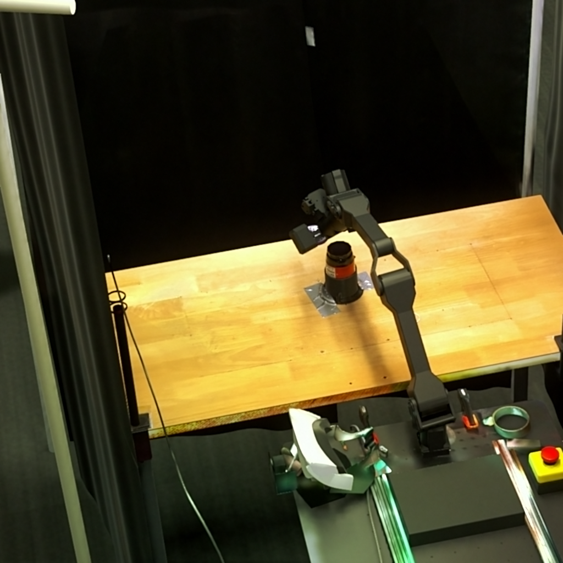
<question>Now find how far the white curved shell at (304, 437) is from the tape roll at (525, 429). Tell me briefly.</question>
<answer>54 centimeters</answer>
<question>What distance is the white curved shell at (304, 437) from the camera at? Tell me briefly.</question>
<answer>The white curved shell at (304, 437) sits about 373 centimeters away.</answer>
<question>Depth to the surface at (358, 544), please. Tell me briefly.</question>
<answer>It's roughly 374 centimeters from the lens.</answer>
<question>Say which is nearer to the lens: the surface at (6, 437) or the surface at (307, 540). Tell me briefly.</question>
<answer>That's the surface at (307, 540).</answer>
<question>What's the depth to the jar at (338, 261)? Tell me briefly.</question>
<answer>Maybe 427 centimeters.</answer>
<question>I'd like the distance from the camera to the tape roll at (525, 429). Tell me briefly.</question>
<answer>395 centimeters from the camera.</answer>
